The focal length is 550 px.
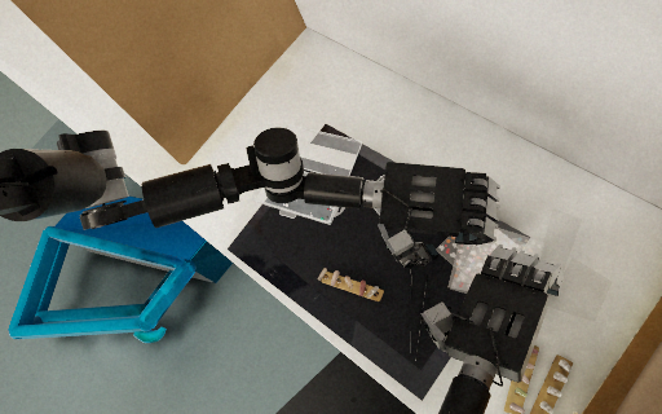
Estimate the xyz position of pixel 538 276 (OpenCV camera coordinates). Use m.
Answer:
(0.285, 0.095, 0.760)

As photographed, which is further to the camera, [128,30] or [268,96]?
[268,96]

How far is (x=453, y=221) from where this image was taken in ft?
2.708

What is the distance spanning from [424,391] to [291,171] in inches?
16.37

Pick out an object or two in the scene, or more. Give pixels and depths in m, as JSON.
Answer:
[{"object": "wooden strip", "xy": [561, 371], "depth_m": 0.859}]

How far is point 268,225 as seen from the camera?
107.6 centimetres

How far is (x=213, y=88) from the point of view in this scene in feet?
3.680

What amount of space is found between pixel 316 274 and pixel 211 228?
0.243m

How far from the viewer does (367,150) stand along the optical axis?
3.562 feet

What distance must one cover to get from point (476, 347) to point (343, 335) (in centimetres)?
29.7

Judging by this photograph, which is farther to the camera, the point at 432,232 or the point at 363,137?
the point at 363,137

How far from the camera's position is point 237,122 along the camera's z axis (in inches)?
46.68

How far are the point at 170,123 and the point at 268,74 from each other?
10.14 inches

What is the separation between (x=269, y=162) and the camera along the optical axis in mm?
813

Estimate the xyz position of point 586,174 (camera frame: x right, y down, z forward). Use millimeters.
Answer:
(446, -58, 968)

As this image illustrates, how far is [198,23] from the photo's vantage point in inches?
39.50

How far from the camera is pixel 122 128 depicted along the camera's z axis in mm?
1254

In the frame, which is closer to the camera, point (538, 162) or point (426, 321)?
point (426, 321)
